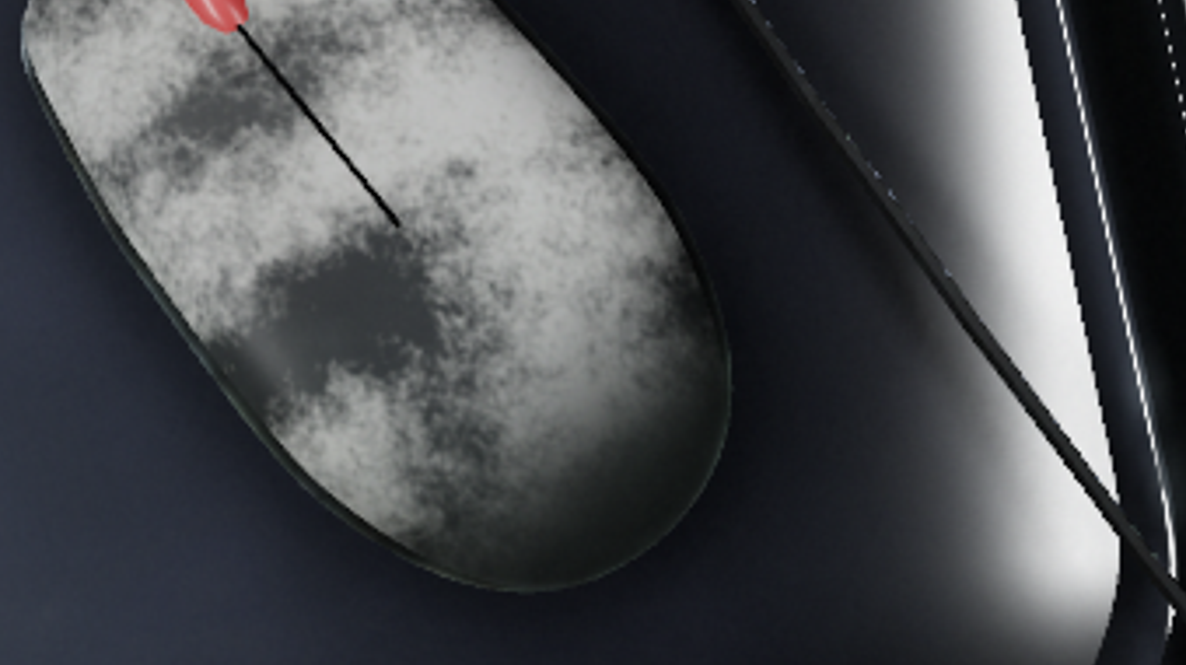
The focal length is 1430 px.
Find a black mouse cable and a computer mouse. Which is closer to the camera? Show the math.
Black mouse cable: pixel (900, 222), depth ≈ 19.5 cm
Computer mouse: pixel (278, 138), depth ≈ 16.5 cm
Comparison: 16.5 < 19.5
Closer to the camera: computer mouse
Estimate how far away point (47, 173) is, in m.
0.20
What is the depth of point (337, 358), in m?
0.16
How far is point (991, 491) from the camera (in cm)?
20.3
